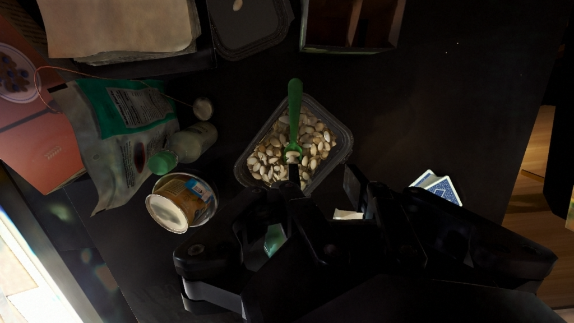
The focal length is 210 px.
[request] how much sideways and how much vertical for the gripper to target the small tub seen at <193, 203>
[reply] 18.4 cm to the left, then 12.0 cm down.
[request] Work out how much the end effector should move sideways and vertically to point at the green spoon seen at <294, 95>.
[reply] 1.5 cm to the left, then 5.3 cm up.
[request] How far in front of the tool tip does the bottle seen at <192, 137> sit along the gripper's pointing direction, ignoring sideways offset?
[reply] 14.2 cm.
[request] remaining gripper advance to the green spoon seen at <294, 95>?
[reply] 16.4 cm.
